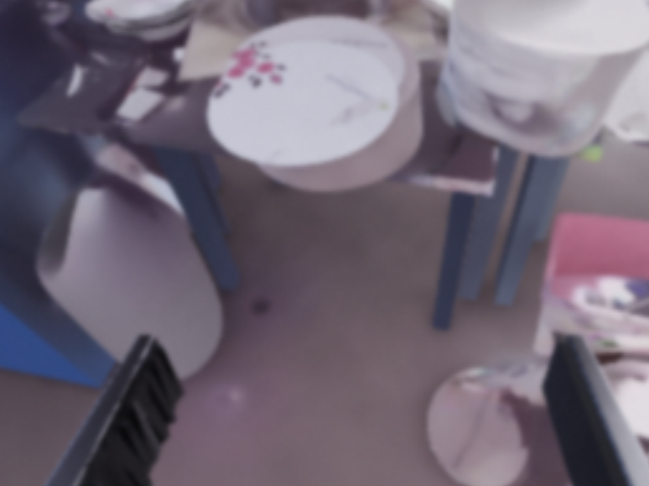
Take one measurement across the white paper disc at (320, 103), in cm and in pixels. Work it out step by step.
Real size ≈ 19.5 cm
Edge pixels: (208, 103), (397, 103)
Apparent size = 397 - 208 = 189 px
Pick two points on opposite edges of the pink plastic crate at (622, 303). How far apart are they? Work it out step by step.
Real size ≈ 24.2 cm
Edge pixels: (641, 221), (641, 351)
Apparent size = 351 - 221 = 130 px
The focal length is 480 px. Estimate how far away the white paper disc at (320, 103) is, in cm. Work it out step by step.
Depth = focal length × real size / apparent size = 480 × 19.5 / 189 = 49.5 cm
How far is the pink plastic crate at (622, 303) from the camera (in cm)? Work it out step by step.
Depth = focal length × real size / apparent size = 480 × 24.2 / 130 = 89.4 cm
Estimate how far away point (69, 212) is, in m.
0.791
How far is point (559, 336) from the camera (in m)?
0.876
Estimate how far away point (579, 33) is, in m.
0.507
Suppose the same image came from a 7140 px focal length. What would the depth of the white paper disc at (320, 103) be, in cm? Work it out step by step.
Depth = focal length × real size / apparent size = 7140 × 19.5 / 189 = 736.7 cm
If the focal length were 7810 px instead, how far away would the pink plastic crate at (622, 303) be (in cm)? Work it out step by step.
Depth = focal length × real size / apparent size = 7810 × 24.2 / 130 = 1453.9 cm
